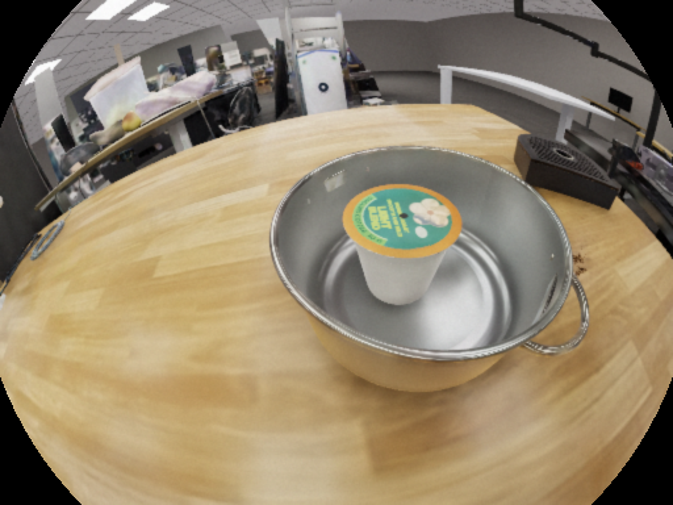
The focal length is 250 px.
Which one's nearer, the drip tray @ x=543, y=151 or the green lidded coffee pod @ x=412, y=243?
The green lidded coffee pod
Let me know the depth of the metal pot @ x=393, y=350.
5.1 cm
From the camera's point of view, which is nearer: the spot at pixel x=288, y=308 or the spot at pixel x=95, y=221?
The spot at pixel x=288, y=308
